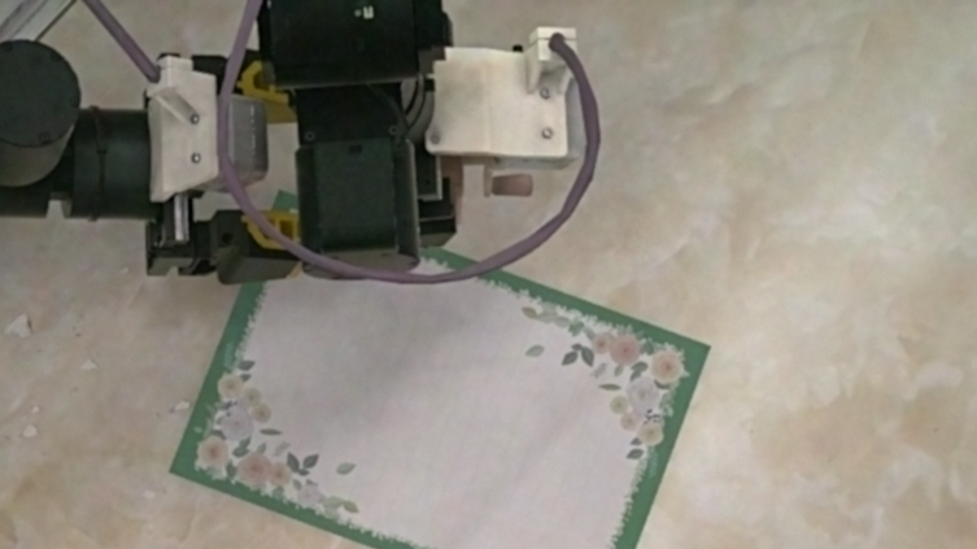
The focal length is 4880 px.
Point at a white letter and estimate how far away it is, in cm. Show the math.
Position in the image: (317, 419)
Opposite edges: (223, 331), (657, 489)
Apparent span = √((657 − 223)² + (489 − 331)²) = 462 px
True span ≈ 24.8 cm
Distance from the camera = focal length × true span / apparent span = 4880 × 24.8 / 462 = 262.0 cm
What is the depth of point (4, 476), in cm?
260.5
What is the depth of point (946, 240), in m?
2.629
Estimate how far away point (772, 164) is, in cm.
263.5
